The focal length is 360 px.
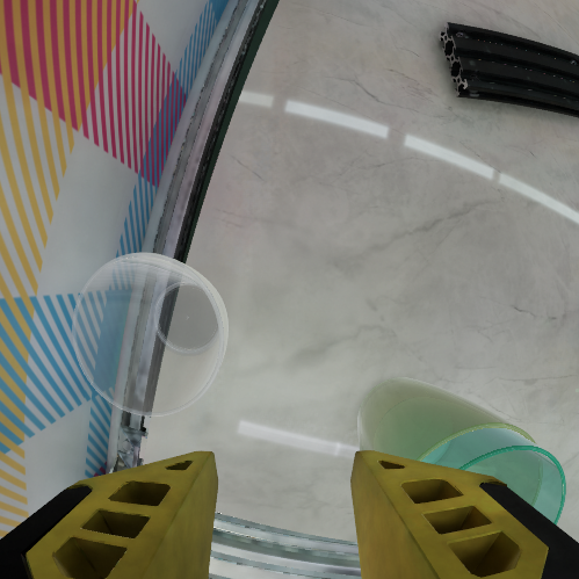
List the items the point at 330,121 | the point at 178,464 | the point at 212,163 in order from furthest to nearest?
1. the point at 212,163
2. the point at 330,121
3. the point at 178,464

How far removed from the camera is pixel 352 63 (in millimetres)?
227

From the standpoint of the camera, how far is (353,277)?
0.759 ft

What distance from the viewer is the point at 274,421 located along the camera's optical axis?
234 mm

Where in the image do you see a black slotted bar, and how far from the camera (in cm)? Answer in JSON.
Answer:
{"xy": [544, 76], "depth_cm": 20.8}

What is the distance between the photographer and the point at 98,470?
279mm

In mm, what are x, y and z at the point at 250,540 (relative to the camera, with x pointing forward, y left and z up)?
(261, 33, -217)

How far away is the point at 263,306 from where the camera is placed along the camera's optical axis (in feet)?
0.758

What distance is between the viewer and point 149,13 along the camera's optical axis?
0.556 feet

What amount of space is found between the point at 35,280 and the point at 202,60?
0.238 meters

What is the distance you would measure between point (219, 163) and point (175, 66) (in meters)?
0.100

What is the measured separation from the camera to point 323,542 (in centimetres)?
25.8

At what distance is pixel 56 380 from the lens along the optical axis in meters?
0.190

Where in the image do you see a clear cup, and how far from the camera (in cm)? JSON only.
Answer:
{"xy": [176, 352], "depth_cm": 22.5}

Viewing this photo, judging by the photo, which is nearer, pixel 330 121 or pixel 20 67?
pixel 20 67

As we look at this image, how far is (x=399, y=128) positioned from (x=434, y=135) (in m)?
0.026

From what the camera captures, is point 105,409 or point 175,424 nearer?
point 175,424

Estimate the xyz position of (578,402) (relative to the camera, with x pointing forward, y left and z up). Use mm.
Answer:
(237, -254, -93)

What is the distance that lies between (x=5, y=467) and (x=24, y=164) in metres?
0.158

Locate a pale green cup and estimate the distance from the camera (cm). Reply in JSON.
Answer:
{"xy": [431, 420], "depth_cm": 13.7}
